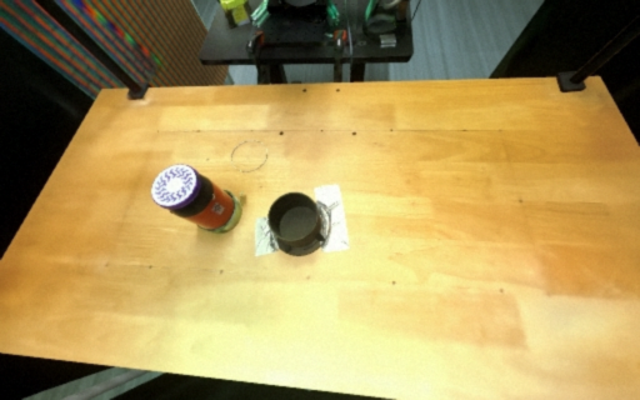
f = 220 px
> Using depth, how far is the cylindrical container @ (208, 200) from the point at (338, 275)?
approximately 23.5 cm
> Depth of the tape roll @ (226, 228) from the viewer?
approximately 39.5 cm
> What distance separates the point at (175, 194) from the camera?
approximately 29.8 cm
